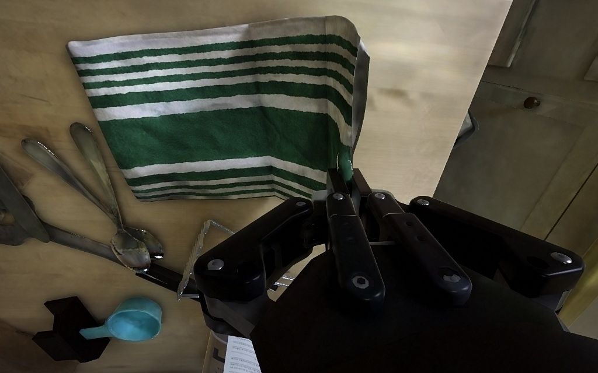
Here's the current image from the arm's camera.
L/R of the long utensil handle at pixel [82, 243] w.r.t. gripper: Left.
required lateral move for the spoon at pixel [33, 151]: Left.
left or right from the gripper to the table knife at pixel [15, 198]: Left.
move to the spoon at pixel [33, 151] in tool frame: 29.7 cm to the left, 1.4 cm down, 11.4 cm forward.
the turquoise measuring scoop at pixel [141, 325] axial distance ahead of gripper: 12.9 cm.
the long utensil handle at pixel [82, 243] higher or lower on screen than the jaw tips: Lower.
